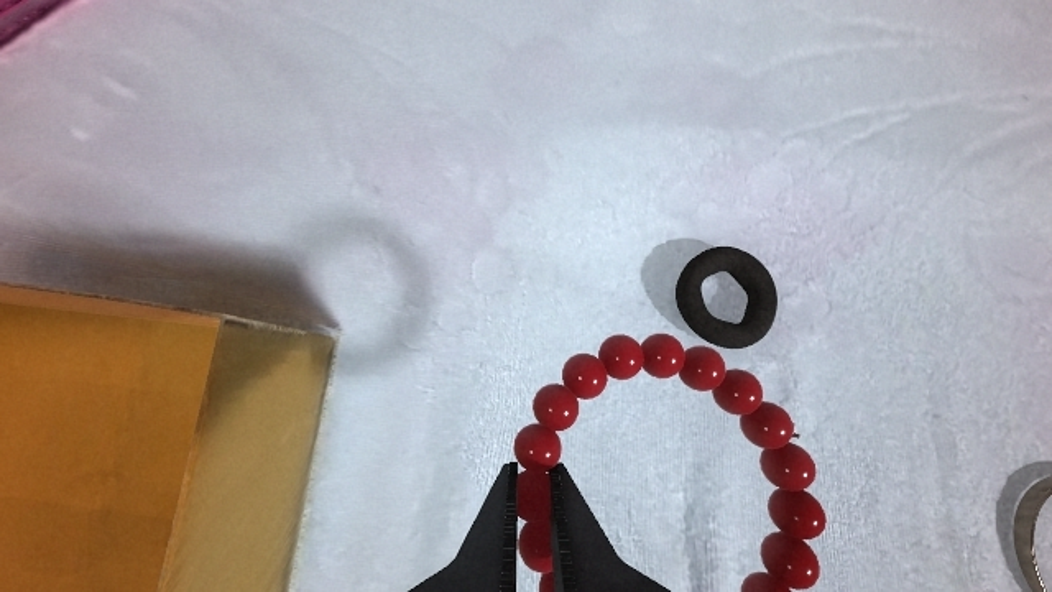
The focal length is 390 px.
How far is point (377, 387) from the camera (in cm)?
17.6
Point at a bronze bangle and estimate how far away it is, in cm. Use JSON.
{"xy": [1024, 538], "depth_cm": 15.9}
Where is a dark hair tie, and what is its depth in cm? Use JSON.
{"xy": [691, 275], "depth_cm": 18.0}
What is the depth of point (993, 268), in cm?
19.0
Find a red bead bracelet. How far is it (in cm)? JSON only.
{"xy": [801, 510], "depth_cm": 7.7}
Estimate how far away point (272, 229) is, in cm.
19.4
